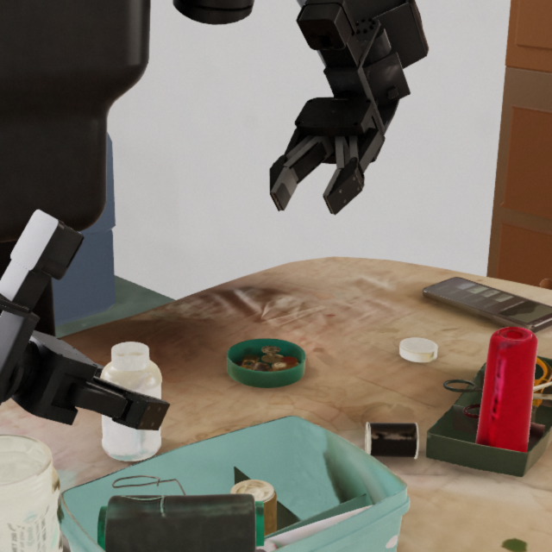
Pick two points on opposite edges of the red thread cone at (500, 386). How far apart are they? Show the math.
Real span ≈ 4.2 cm
Edge pixels: (483, 384), (532, 391)
Span in the image = √((532 − 483)² + (391 − 384)²) = 49 px
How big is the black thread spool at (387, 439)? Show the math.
Real span ≈ 5.1 cm
Edge pixels: (365, 439), (419, 440)
Span in the image = √((419 − 365)² + (440 − 439)²) = 54 px
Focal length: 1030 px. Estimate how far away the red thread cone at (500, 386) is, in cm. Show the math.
Distance = focal length × real span / span in the image = 1030 × 4.2 / 49 = 88.3 cm
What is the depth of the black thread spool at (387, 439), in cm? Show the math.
Distance = focal length × real span / span in the image = 1030 × 5.1 / 54 = 97.3 cm
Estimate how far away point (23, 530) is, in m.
0.736
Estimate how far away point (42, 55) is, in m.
0.962
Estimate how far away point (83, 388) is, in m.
0.836
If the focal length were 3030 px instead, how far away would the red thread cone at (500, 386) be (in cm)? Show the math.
Distance = focal length × real span / span in the image = 3030 × 4.2 / 49 = 259.7 cm
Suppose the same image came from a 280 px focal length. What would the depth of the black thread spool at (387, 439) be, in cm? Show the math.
Distance = focal length × real span / span in the image = 280 × 5.1 / 54 = 26.4 cm
